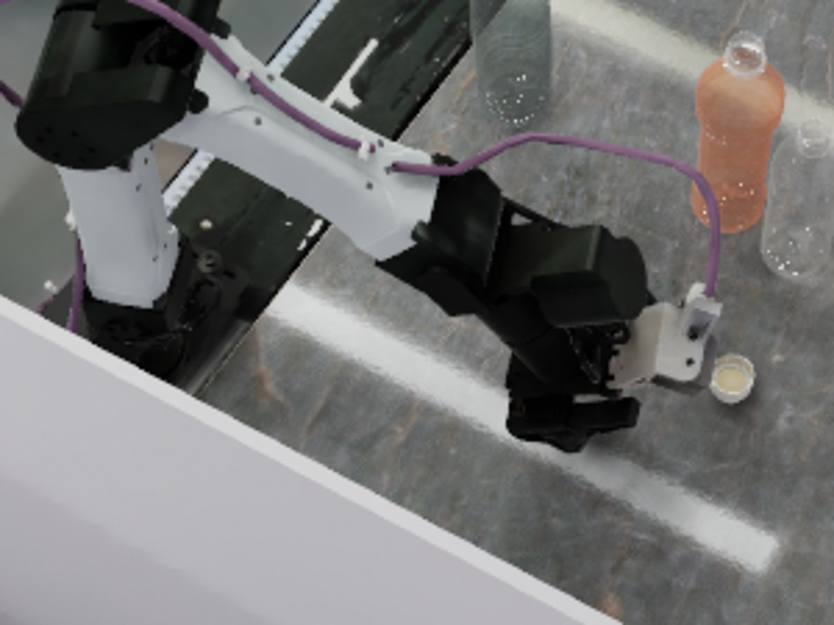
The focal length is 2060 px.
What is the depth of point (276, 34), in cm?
176.4
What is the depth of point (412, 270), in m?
1.344
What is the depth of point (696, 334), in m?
1.428
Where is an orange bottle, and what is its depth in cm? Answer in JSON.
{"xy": [740, 129], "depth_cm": 153.0}
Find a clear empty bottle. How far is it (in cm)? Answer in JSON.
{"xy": [821, 179], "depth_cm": 153.5}
